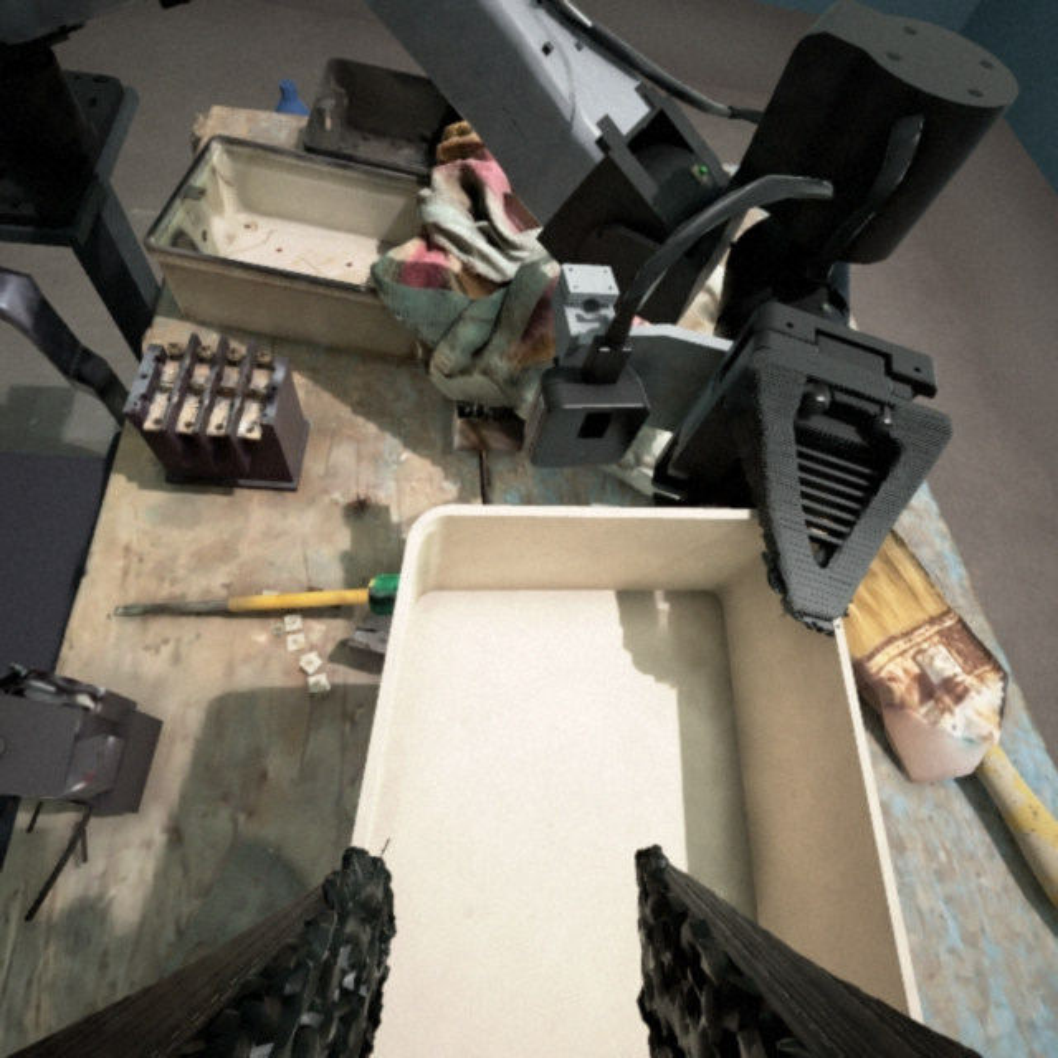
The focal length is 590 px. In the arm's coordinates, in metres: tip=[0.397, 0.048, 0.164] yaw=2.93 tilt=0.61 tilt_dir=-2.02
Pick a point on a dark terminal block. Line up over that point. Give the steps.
Dark terminal block: pixel (230, 442)
Where the gripper would land: (463, 867)
Offset right in the image: about -0.134 m
Offset up in the image: about 0.201 m
Image right, in the arm's axes = (cos(yaw), sin(yaw)) = (cos(2.93), sin(2.93)) = (-0.978, 0.210)
Image up, in the arm's axes = (-sin(yaw), cos(yaw)) = (-0.210, -0.978)
Move = offset right * image right + offset up * image up = -0.134 * (-0.978, 0.210) + 0.201 * (-0.210, -0.978) = (0.089, -0.225) m
Goal = tip + move = (0.397, 0.048) + (0.089, -0.225) = (0.486, -0.177) m
Length of the move = sqrt(0.089^2 + (-0.225)^2) = 0.242 m
Lined up before the move (within 0.02 m)? 0.242 >= 0.02, so no
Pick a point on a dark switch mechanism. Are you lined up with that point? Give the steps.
Dark switch mechanism: pixel (114, 756)
Where the gripper would land: (463, 867)
Offset right in the image: about -0.152 m
Offset up in the image: about 0.039 m
Image right, in the arm's axes = (cos(yaw), sin(yaw)) = (cos(2.93), sin(2.93)) = (-0.978, 0.210)
Image up, in the arm's axes = (-sin(yaw), cos(yaw)) = (-0.210, -0.978)
Move = offset right * image right + offset up * image up = -0.152 * (-0.978, 0.210) + 0.039 * (-0.210, -0.978) = (0.140, -0.070) m
Goal = tip + move = (0.397, 0.048) + (0.140, -0.070) = (0.537, -0.022) m
Length of the move = sqrt(0.140^2 + (-0.070)^2) = 0.157 m
Lined up (within 0.02 m)? 0.157 >= 0.02, so no
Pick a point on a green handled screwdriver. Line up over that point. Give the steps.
Green handled screwdriver: pixel (384, 602)
Where the gripper would land: (463, 867)
Offset right in the image: about -0.043 m
Offset up in the image: about 0.122 m
Image right, in the arm's axes = (cos(yaw), sin(yaw)) = (cos(2.93), sin(2.93)) = (-0.978, 0.210)
Image up, in the arm's axes = (-sin(yaw), cos(yaw)) = (-0.210, -0.978)
Move = offset right * image right + offset up * image up = -0.043 * (-0.978, 0.210) + 0.122 * (-0.210, -0.978) = (0.016, -0.128) m
Goal = tip + move = (0.397, 0.048) + (0.016, -0.128) = (0.413, -0.080) m
Length of the move = sqrt(0.016^2 + (-0.128)^2) = 0.129 m
Lined up before the move (within 0.02 m)? 0.129 >= 0.02, so no
